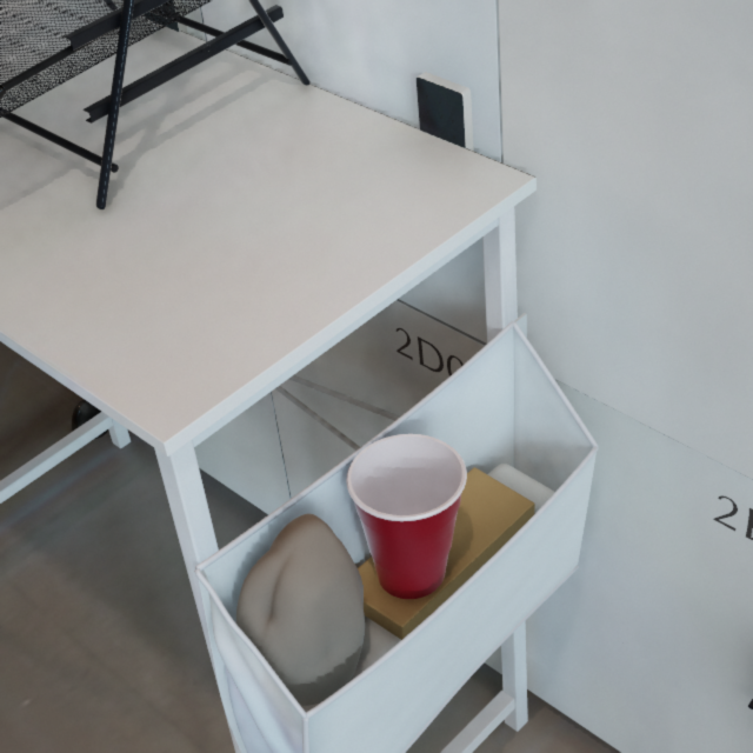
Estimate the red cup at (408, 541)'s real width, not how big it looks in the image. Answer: 85 millimetres
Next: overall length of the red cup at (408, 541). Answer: 135 millimetres
